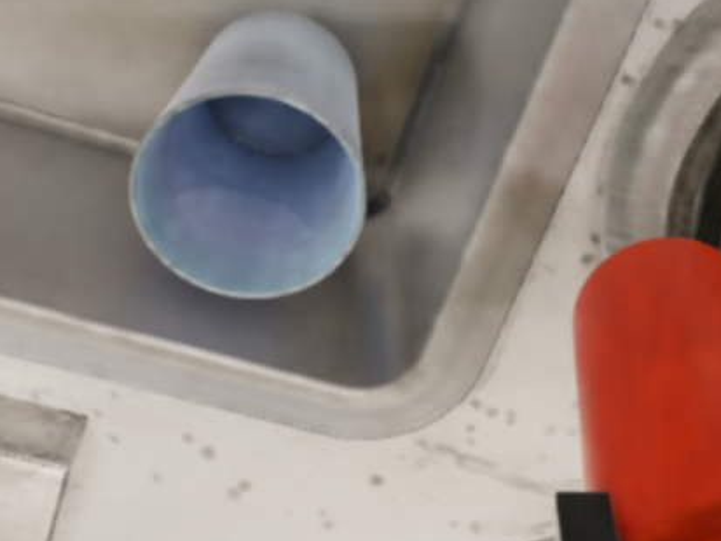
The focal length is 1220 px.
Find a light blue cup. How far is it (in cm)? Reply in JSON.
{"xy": [254, 131], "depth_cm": 31.3}
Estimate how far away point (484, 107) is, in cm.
26.9
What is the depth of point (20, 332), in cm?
26.1
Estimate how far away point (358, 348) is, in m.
0.287
